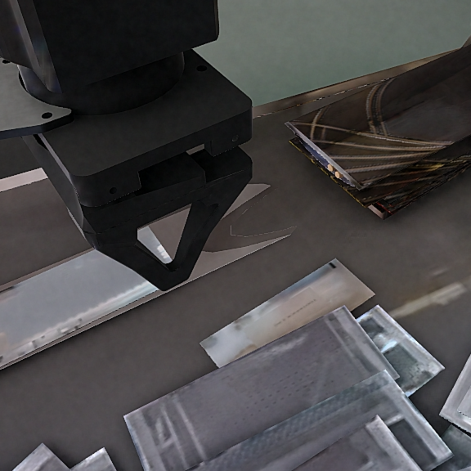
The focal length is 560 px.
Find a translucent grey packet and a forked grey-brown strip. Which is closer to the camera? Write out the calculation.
Translucent grey packet: at (204, 428), depth ≈ 25.5 cm
Forked grey-brown strip: at (226, 248), depth ≈ 33.5 cm
Compare the depths: 25.5 < 33.5
Answer: translucent grey packet
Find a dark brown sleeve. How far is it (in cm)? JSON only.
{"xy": [447, 86], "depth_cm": 39.0}
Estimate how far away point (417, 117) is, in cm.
36.7
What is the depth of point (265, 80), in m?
1.636
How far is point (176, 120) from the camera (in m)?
0.182
